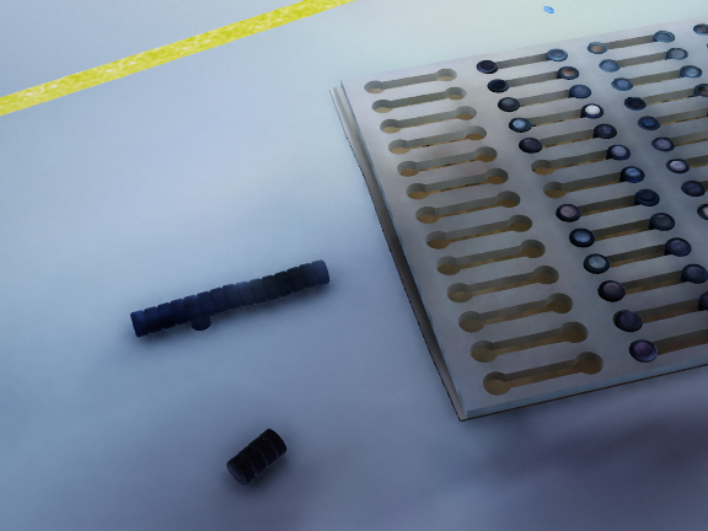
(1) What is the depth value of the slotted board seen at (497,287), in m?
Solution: 0.432 m
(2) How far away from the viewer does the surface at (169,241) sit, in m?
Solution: 0.460 m
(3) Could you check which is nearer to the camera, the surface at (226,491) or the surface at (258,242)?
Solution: The surface at (226,491)
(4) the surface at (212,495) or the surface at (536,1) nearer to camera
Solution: The surface at (212,495)
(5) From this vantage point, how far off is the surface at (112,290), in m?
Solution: 0.442 m
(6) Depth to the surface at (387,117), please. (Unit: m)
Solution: 0.503 m
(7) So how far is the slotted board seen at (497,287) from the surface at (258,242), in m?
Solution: 0.106 m
